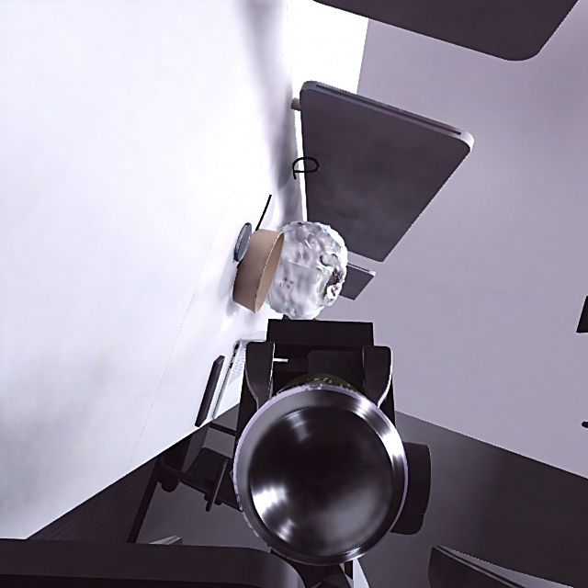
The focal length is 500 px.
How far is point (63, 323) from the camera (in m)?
0.40
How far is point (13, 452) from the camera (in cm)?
39.0
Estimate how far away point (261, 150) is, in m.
0.85
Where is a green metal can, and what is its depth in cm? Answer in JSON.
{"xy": [324, 480], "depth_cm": 16.7}
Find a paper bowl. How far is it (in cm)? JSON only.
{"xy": [259, 253], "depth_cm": 98.0}
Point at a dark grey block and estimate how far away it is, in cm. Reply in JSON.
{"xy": [208, 401], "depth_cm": 107.9}
